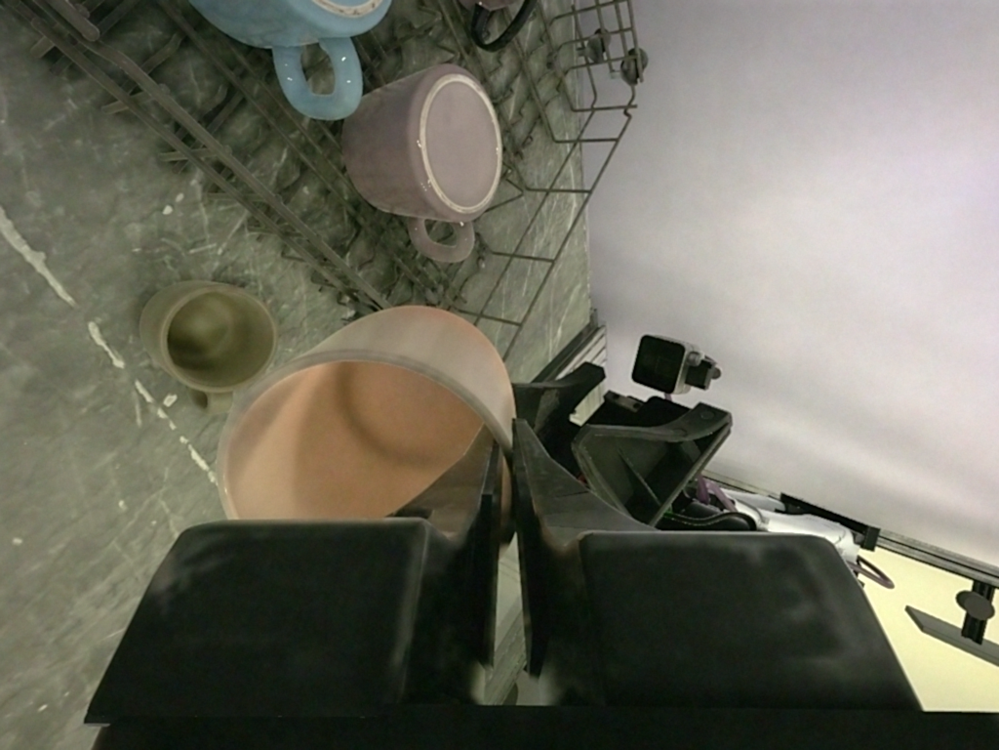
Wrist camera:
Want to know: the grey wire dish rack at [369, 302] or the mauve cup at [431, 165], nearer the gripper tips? the grey wire dish rack
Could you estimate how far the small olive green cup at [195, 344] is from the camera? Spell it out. eleven inches
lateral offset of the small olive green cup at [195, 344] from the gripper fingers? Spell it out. left: eight inches
